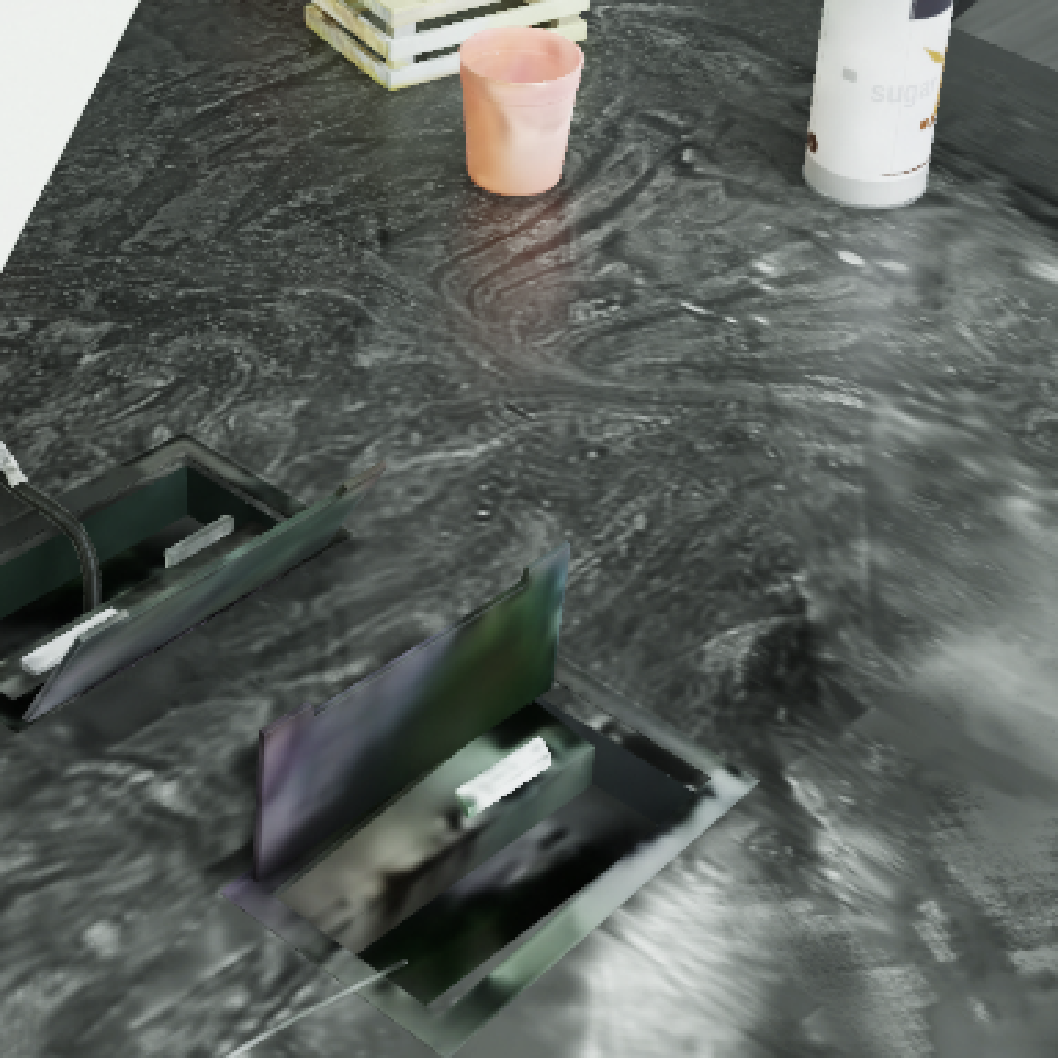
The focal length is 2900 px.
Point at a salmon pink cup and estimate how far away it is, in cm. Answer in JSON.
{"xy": [508, 78], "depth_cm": 180.0}
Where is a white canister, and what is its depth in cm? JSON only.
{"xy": [863, 114], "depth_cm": 175.8}
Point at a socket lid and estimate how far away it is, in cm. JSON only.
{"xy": [293, 805], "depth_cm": 127.5}
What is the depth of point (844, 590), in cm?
148.2
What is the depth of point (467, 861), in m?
1.340
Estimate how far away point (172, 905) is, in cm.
127.1
